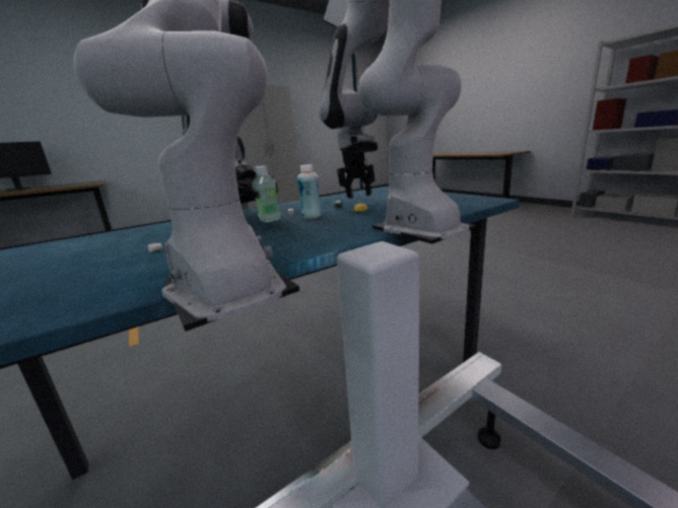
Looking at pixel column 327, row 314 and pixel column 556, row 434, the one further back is pixel column 327, row 314.
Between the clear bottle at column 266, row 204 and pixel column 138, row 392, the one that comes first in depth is the clear bottle at column 266, row 204.
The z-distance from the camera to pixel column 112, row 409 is 133 cm.
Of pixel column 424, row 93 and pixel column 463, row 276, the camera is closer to pixel column 424, row 93.
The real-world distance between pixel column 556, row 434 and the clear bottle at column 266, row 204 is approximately 102 cm.
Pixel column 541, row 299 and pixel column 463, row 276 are 52 cm apart.
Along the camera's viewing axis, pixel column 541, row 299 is 184 cm out.
